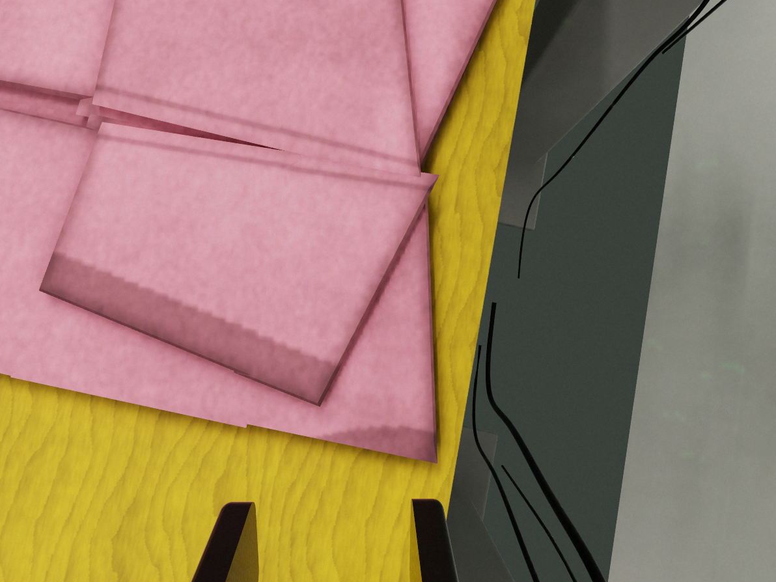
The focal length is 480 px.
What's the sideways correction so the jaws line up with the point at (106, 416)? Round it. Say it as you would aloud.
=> Left: eight centimetres.
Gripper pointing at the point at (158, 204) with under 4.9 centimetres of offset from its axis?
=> No.
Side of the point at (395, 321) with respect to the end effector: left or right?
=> Right.
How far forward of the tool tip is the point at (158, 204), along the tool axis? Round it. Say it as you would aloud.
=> Seven centimetres.
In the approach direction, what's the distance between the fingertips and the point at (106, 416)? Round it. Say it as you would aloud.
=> Six centimetres.
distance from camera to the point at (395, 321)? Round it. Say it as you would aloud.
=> Sixteen centimetres.
